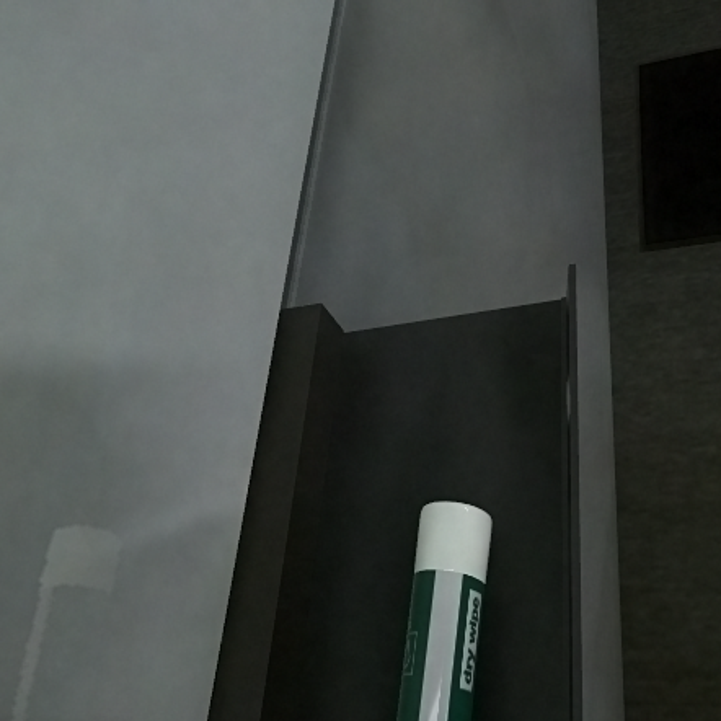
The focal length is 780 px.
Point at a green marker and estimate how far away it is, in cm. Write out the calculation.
Pixel: (451, 584)
Edges: (401, 685), (472, 693)
Apparent size = sqrt((472 - 401)**2 + (693 - 685)**2) = 71 px
True size ~ 1.5 cm
Distance = focal length * true size / apparent size = 780 * 1.5 / 71 = 16.5 cm
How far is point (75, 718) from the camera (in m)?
0.137
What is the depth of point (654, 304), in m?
1.255
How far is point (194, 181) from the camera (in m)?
0.185
